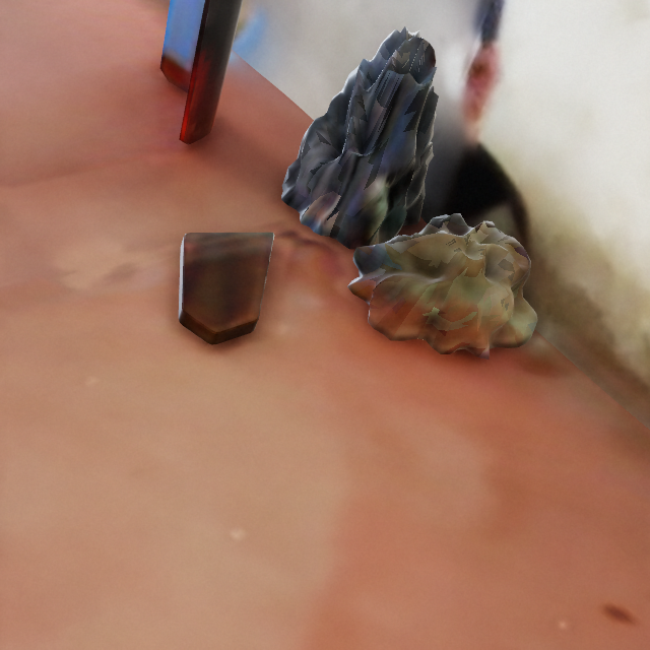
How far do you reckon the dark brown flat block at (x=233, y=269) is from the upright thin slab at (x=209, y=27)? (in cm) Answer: 14.0
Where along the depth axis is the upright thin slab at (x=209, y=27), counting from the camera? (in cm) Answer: 60.6
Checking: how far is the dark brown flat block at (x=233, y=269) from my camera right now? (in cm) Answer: 56.1
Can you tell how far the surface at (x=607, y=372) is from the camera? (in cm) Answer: 60.5
